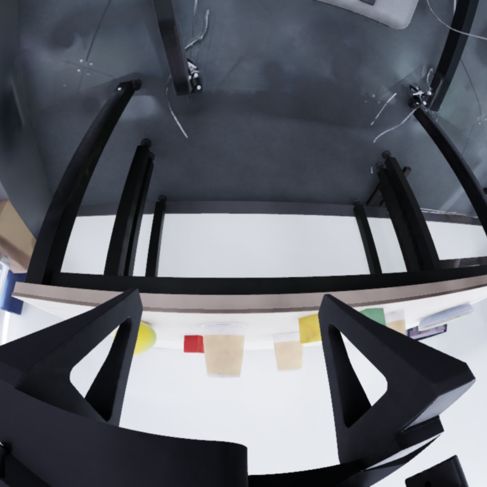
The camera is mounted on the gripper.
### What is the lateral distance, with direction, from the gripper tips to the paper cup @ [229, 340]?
Left 0.3 inches.

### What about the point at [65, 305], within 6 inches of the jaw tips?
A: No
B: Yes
A

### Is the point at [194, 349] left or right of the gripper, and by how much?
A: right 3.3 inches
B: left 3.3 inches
B

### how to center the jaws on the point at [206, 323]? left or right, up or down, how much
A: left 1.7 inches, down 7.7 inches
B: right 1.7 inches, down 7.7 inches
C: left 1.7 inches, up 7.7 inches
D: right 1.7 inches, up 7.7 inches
A

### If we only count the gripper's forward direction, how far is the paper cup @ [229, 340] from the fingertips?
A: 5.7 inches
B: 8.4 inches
A

